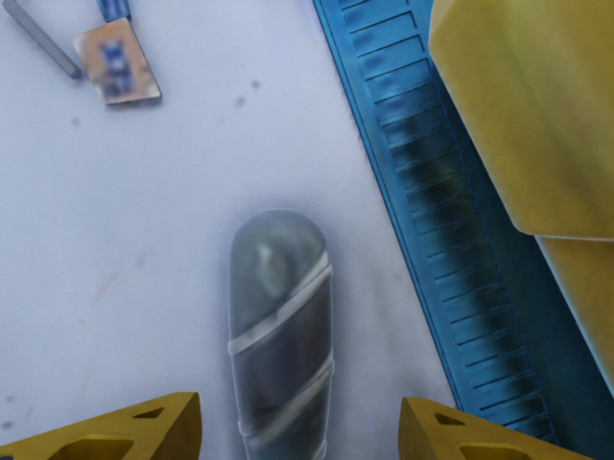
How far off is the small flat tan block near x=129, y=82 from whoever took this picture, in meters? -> 0.106 m
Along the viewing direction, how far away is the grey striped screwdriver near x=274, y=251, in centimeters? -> 8.7 cm
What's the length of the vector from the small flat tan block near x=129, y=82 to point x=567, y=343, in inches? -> 5.5 in
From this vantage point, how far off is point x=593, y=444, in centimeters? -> 11.2 cm
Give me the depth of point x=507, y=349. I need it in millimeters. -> 111 mm
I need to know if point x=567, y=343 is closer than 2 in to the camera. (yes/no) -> No
